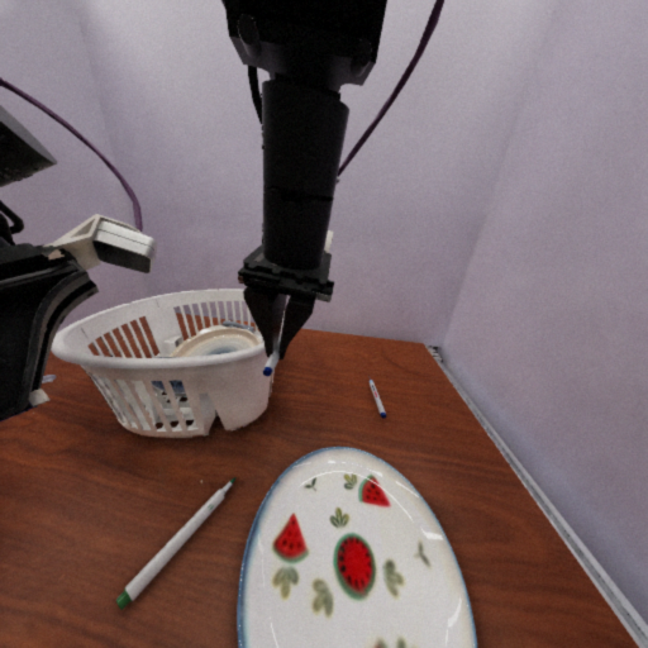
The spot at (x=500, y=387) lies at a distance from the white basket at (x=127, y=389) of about 69.5 centimetres.
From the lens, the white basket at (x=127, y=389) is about 30.0 centimetres away.
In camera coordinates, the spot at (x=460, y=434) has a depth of 34.4 centimetres.
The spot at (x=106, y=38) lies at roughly 53.3 centimetres from the camera.
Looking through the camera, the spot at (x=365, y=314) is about 69.1 centimetres away.
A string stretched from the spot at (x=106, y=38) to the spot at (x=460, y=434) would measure 133.2 centimetres.
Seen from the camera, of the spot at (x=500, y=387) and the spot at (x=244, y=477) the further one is the spot at (x=500, y=387).
